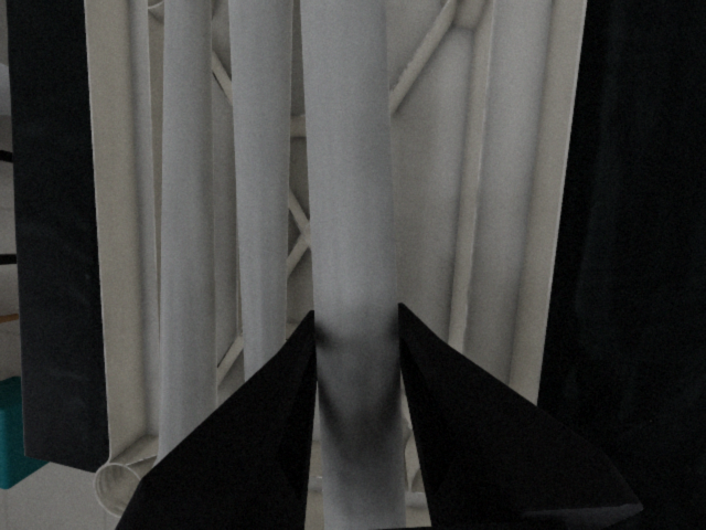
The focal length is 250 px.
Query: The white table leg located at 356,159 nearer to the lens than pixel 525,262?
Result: yes
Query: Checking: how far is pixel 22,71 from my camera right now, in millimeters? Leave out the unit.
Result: 259
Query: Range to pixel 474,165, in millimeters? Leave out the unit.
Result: 187
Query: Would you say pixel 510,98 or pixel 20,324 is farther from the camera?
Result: pixel 20,324
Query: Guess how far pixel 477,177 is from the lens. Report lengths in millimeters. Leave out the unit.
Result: 182
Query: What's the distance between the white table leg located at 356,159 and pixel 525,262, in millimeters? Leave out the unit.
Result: 198
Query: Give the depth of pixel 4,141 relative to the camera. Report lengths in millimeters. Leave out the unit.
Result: 1133
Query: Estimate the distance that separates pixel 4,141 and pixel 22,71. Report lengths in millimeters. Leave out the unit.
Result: 1550
